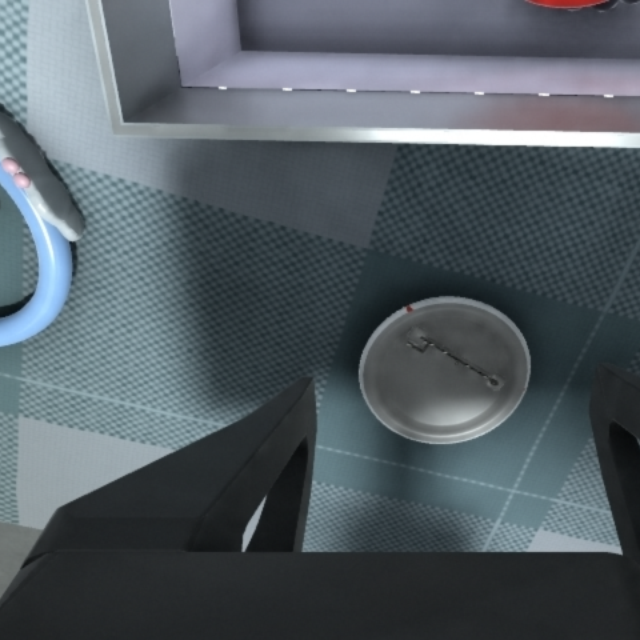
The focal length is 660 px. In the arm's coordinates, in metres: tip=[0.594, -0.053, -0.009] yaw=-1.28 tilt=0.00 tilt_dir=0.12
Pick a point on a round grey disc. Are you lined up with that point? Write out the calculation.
Round grey disc: pixel (438, 360)
Going straight down, the gripper lands at: (449, 362)
Error right in the image ≈ -0.003 m
Error up in the image ≈ 0.001 m
Image right, in the arm's axes = (cos(yaw), sin(yaw)) = (cos(-1.28), sin(-1.28)) = (0.287, -0.958)
Image up, in the arm's axes = (-sin(yaw), cos(yaw)) = (0.958, 0.287)
Move = error right × image right + error up × image up = -0.003 × (0.287, -0.958) + 0.001 × (0.958, 0.287) = (0.000, 0.003) m
New position = tip + move = (0.594, -0.053) + (0.000, 0.003) = (0.594, -0.050) m
Distance to move = √(0.000² + 0.003²) = 0.003 m
Lined up (within 0.02 m)? 0.003 < 0.02, so yes
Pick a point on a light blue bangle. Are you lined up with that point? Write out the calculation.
Light blue bangle: pixel (30, 186)
Going straight down, the gripper lands at: (449, 362)
Error right in the image ≈ -0.089 m
Error up in the image ≈ 0.049 m
Image right, in the arm's axes = (cos(yaw), sin(yaw)) = (cos(-1.28), sin(-1.28)) = (0.287, -0.958)
Image up, in the arm's axes = (-sin(yaw), cos(yaw)) = (0.958, 0.287)
Move = error right × image right + error up × image up = -0.089 × (0.287, -0.958) + 0.049 × (0.958, 0.287) = (0.021, 0.099) m
New position = tip + move = (0.594, -0.053) + (0.021, 0.099) = (0.615, 0.046) m
Distance to move = √(0.021² + 0.099²) = 0.101 m
Lined up (within 0.02 m)? 0.101 ≥ 0.02, so no
